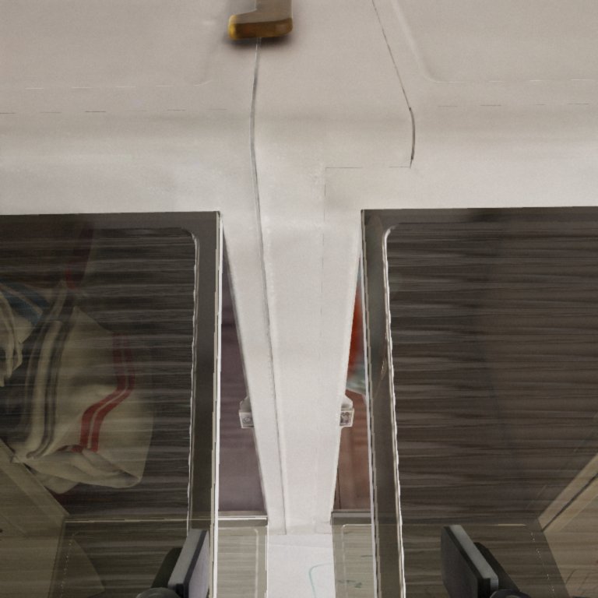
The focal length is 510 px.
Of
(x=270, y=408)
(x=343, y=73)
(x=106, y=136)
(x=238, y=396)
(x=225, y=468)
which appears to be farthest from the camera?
(x=238, y=396)

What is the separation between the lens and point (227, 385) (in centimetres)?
66.4

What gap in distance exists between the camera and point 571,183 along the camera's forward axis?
0.214 metres

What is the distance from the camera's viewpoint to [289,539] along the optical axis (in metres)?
1.258

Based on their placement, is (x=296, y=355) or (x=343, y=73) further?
(x=296, y=355)

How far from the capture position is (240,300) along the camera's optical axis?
266 mm

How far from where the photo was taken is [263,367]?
0.312 meters

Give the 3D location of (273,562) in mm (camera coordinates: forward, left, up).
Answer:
(1342, 67, -695)

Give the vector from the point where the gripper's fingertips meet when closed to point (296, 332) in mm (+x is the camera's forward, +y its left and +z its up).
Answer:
(86, 12, 72)

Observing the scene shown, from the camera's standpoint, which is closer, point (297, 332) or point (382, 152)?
point (382, 152)

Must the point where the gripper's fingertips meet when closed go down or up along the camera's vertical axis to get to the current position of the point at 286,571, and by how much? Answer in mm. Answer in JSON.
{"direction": "down", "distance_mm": 646}

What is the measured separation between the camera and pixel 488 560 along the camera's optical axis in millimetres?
170

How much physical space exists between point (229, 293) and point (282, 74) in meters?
0.477

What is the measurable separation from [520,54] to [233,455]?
0.500 metres

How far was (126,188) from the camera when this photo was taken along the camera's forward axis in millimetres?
214

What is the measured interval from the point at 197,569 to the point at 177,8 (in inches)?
11.48

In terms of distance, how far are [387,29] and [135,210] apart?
0.161 meters

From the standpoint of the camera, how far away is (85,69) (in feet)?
0.790

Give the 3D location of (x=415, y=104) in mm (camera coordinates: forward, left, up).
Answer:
(209, -48, 80)

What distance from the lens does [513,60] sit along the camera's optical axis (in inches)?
9.57

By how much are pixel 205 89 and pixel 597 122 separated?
0.527 feet

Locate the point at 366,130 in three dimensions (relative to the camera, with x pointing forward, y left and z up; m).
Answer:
(0.201, -0.027, 0.067)

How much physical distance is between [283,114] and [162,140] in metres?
0.049

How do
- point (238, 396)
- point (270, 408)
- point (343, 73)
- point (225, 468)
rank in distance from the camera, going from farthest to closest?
point (238, 396), point (225, 468), point (270, 408), point (343, 73)

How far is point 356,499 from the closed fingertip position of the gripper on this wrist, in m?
0.387

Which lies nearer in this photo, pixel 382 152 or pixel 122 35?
pixel 382 152

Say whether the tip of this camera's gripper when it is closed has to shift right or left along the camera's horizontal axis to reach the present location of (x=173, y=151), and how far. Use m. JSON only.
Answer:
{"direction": "left", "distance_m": 0.060}
